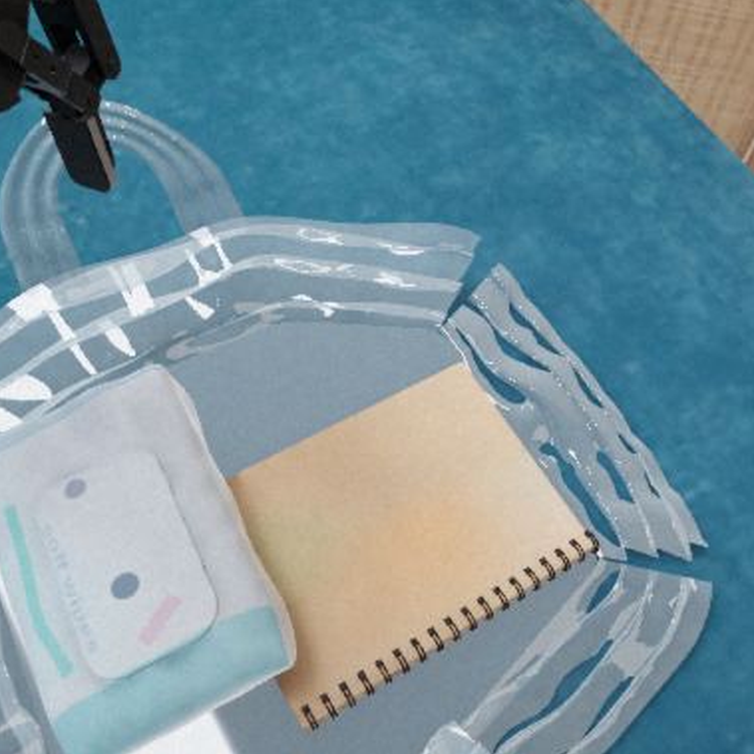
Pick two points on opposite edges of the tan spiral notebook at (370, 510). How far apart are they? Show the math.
Real size ~ 14.6 cm
Opposite edges: (320, 431), (452, 638)
Size in the image = sqrt((452 - 320)**2 + (638 - 431)**2) = 246 px
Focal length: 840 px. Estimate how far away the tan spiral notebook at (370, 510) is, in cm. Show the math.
Distance from the camera = focal length * real size / size in the image = 840 * 14.6 / 246 = 49.9 cm
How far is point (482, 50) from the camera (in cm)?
68.9
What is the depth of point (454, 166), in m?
0.63
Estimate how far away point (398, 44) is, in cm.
67.9
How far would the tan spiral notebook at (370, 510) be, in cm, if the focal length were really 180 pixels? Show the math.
Distance from the camera = focal length * real size / size in the image = 180 * 14.6 / 246 = 10.7 cm
